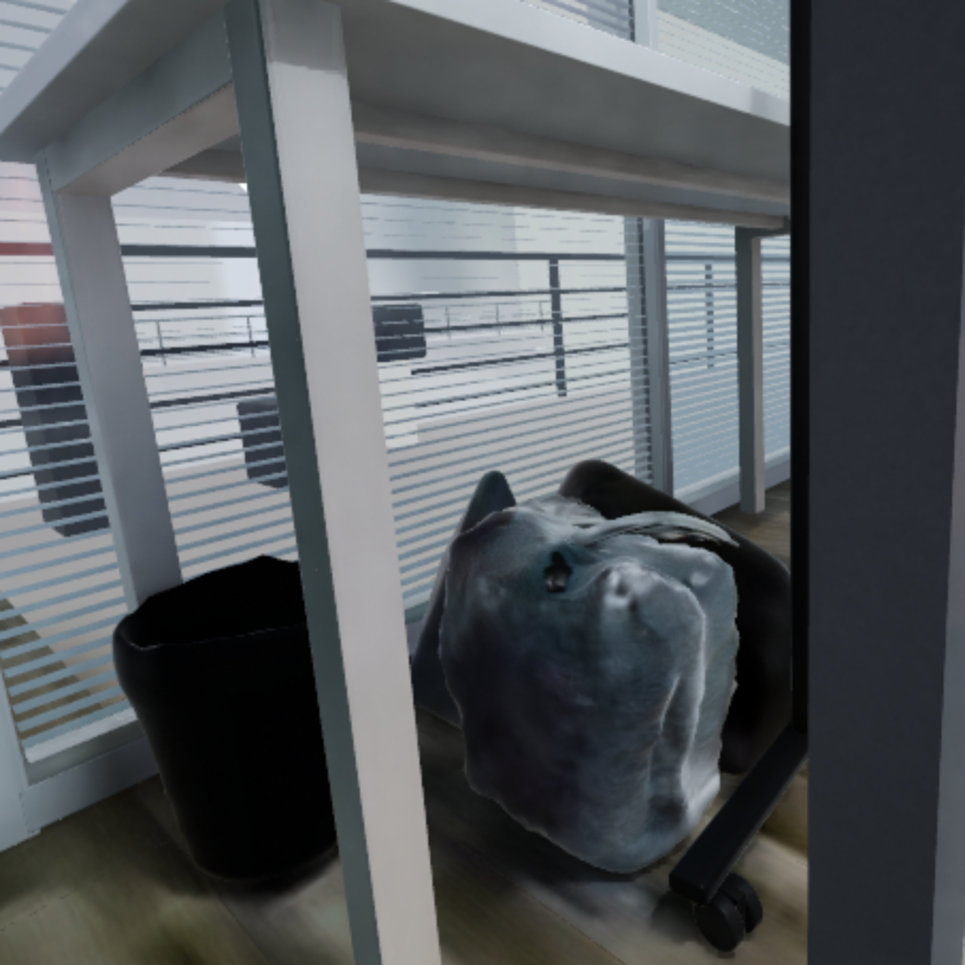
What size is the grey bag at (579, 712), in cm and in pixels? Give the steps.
Real size ≈ 31.7 cm
Opposite edges: (560, 847), (607, 520)
Size in the image = sqrt((607 - 560)^2 + (847 - 520)^2) = 330 px
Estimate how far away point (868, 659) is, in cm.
29.9
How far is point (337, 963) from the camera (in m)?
0.63
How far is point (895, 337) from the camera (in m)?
0.27
